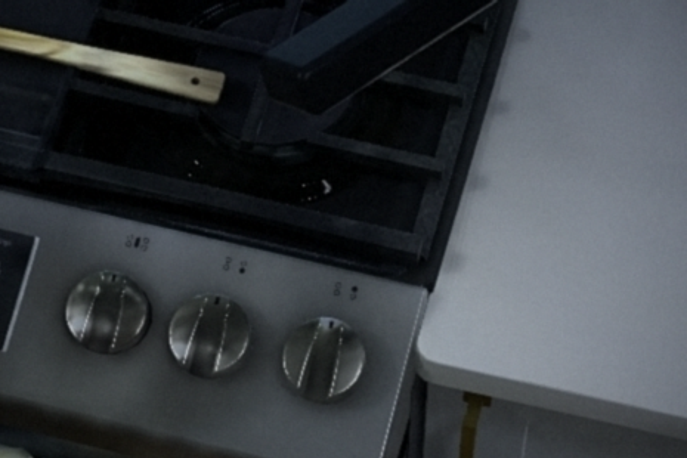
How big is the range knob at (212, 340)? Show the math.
True size ≈ 5.5 cm
Endpoints: (191, 298), (230, 375)
Apparent size = √((230 − 191)² + (375 − 298)²) = 86 px
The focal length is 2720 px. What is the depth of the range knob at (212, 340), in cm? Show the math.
Distance = focal length × true size / apparent size = 2720 × 5.5 / 86 = 174.0 cm
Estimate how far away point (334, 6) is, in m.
1.89
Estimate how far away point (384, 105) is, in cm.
183.9
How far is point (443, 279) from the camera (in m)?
1.75
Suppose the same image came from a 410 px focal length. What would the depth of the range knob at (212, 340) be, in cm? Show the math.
Distance = focal length × true size / apparent size = 410 × 5.5 / 86 = 26.2 cm
